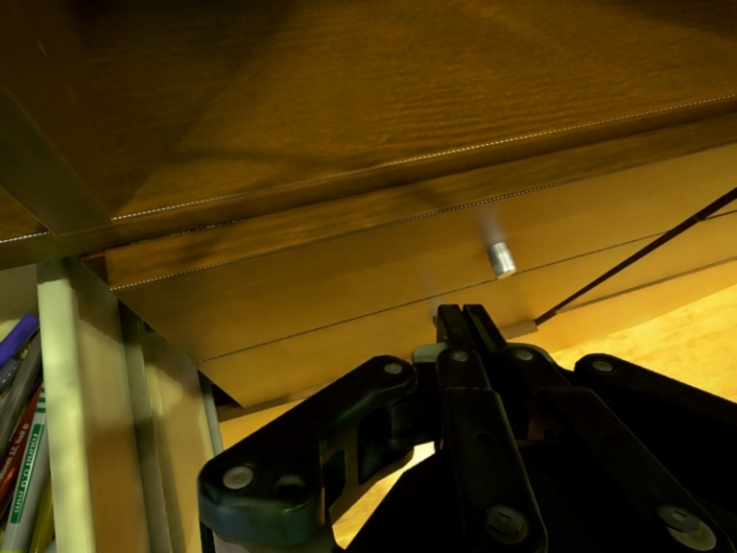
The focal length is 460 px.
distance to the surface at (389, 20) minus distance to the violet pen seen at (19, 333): -37 millimeters
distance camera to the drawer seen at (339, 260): 197 millimeters
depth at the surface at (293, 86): 182 millimeters
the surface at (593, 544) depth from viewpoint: 70 millimeters
